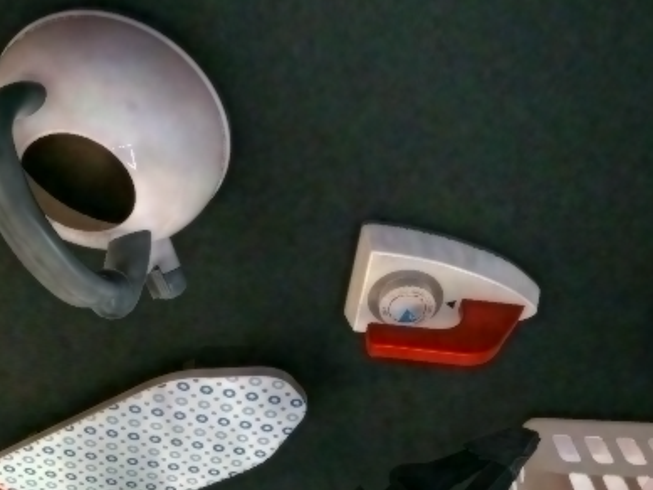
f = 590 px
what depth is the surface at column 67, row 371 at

45.4 cm

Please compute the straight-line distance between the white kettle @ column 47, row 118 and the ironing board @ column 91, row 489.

34.8 cm

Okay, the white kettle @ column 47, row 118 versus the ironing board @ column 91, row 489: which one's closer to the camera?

the white kettle

